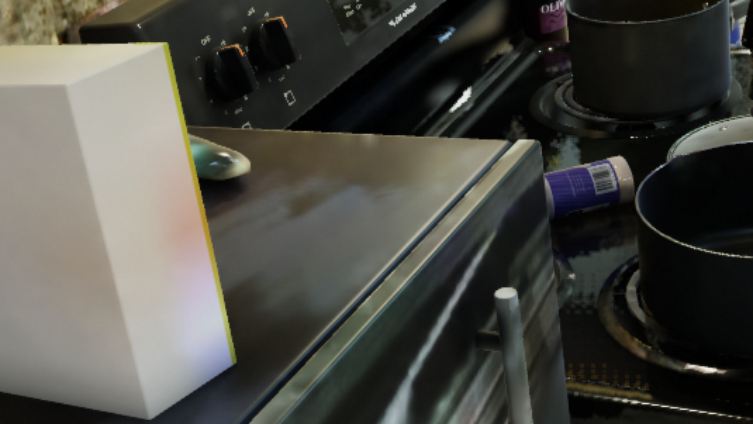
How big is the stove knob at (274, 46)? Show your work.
True size ≈ 4.6 cm
Opposite edges: (261, 19), (285, 67)
Size in pixels = √((285 - 261)² + (67 - 19)²) = 54 px
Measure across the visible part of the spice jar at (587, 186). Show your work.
True size ≈ 4.3 cm
Opposite edges: (583, 164), (593, 209)
Size in pixels = √((593 - 583)² + (209 - 164)²) = 46 px
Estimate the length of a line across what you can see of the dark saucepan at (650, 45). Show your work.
True size ≈ 17.0 cm
Opposite edges: (568, 45), (730, 45)
Size in pixels = 730 - 568 = 162 px
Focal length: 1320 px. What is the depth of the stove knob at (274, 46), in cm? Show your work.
Depth = focal length × true size / size in pixels = 1320 × 4.6 / 54 = 112.4 cm
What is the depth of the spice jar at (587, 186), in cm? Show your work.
Depth = focal length × true size / size in pixels = 1320 × 4.3 / 46 = 123.4 cm
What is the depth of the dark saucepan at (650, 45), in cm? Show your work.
Depth = focal length × true size / size in pixels = 1320 × 17.0 / 162 = 138.5 cm
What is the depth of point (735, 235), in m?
1.134
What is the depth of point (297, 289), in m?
0.717
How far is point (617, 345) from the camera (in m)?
1.044
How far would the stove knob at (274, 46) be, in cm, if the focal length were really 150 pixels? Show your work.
Depth = focal length × true size / size in pixels = 150 × 4.6 / 54 = 12.8 cm
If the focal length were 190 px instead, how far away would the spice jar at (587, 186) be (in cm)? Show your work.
Depth = focal length × true size / size in pixels = 190 × 4.3 / 46 = 17.8 cm
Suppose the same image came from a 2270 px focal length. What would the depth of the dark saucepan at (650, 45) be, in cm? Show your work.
Depth = focal length × true size / size in pixels = 2270 × 17.0 / 162 = 238.2 cm
